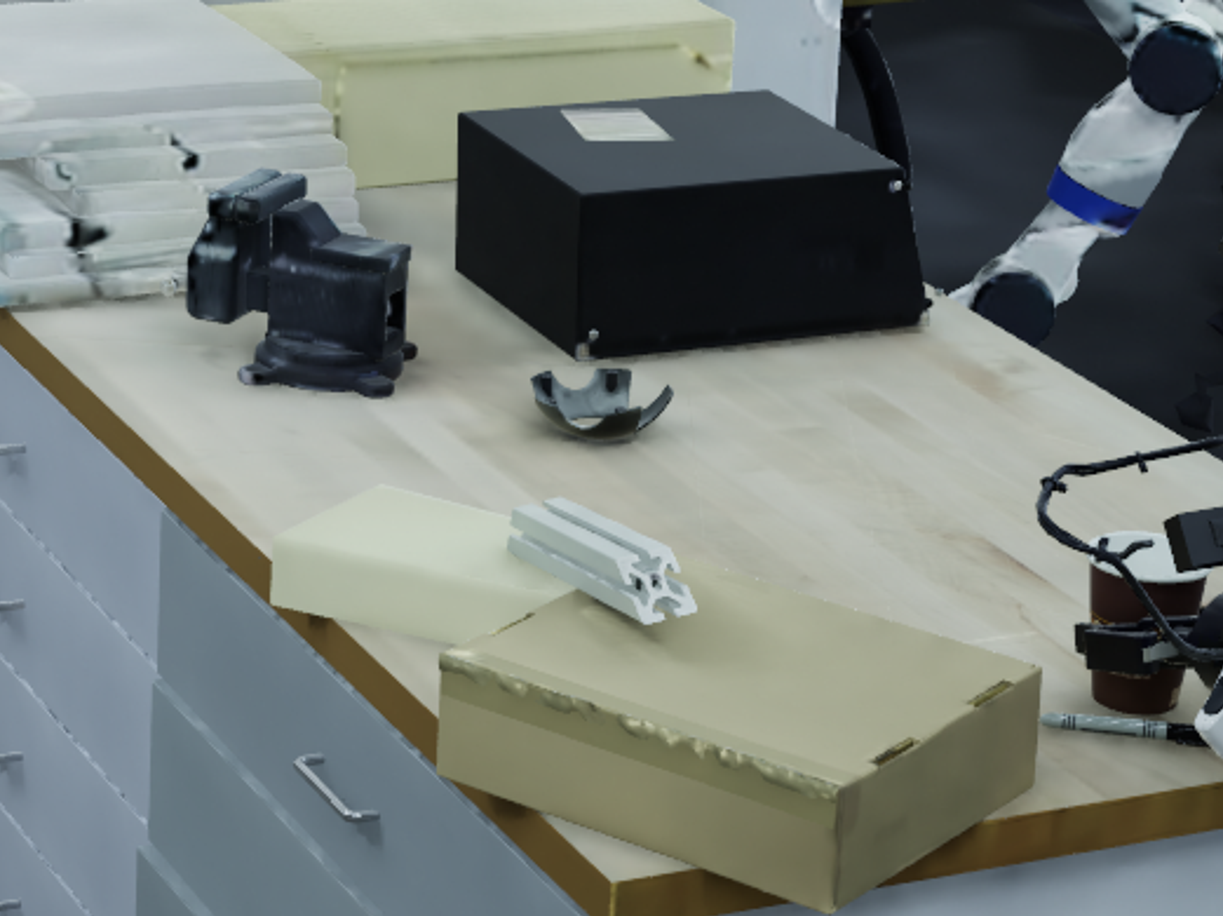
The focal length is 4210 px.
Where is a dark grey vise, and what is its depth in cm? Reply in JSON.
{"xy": [339, 287], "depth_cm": 340.1}
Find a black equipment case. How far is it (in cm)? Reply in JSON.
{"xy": [759, 174], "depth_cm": 354.3}
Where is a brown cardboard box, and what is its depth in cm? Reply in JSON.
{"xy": [811, 726], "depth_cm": 263.3}
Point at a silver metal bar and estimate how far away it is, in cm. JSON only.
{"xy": [618, 562], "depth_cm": 271.9}
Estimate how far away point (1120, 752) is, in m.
2.85
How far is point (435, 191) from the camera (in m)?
3.94
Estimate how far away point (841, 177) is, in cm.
356.8
